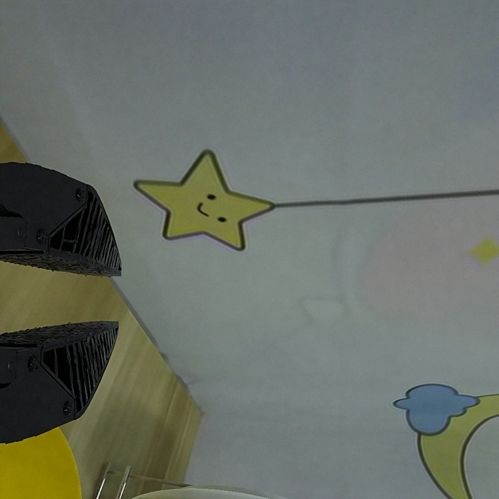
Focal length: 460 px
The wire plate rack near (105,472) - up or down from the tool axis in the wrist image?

Down

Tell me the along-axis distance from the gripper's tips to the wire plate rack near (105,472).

161 millimeters

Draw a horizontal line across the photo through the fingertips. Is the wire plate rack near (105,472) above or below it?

Below

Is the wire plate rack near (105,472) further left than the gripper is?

Yep

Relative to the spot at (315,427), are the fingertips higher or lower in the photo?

Higher

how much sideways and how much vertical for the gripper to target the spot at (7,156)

Left by 96 millimeters, up by 85 millimeters

